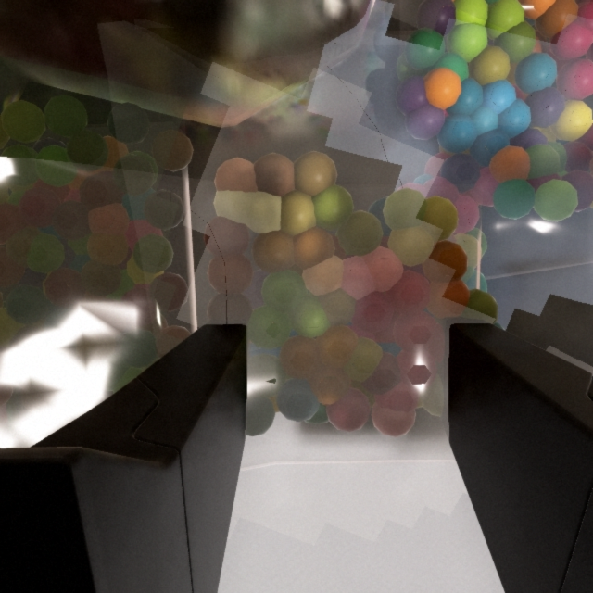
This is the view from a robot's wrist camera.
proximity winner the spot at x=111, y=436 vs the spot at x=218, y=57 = the spot at x=111, y=436
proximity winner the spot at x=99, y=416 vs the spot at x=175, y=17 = the spot at x=99, y=416
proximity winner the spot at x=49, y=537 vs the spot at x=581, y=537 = the spot at x=49, y=537
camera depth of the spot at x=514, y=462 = 79 mm
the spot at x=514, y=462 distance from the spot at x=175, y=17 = 82 mm
